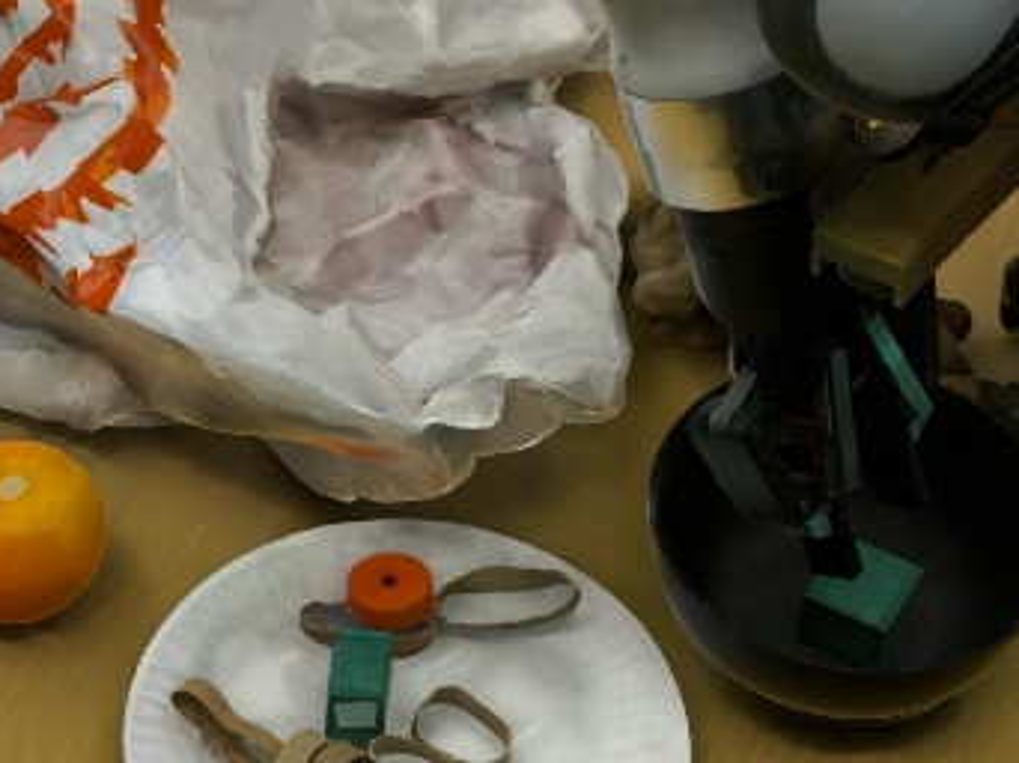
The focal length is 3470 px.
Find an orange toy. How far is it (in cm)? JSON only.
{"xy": [49, 532], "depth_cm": 138.9}
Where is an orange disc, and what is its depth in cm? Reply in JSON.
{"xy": [397, 603], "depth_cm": 141.5}
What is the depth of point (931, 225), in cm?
123.1
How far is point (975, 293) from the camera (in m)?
1.598
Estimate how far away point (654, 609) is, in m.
1.460
